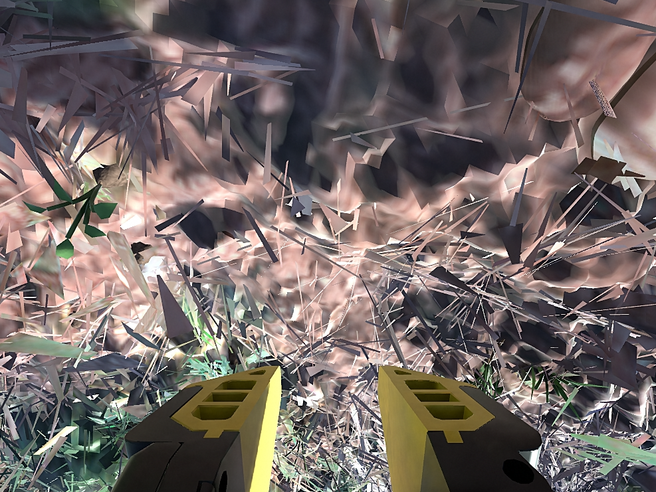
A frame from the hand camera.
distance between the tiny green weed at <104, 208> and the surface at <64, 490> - 28 cm
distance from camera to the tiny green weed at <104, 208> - 14 cm
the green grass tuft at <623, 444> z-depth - 19 cm
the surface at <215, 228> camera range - 18 cm
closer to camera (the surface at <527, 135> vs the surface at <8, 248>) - The surface at <527, 135>
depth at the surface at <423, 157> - 13 cm
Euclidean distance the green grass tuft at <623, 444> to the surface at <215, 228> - 22 cm
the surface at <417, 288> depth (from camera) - 23 cm
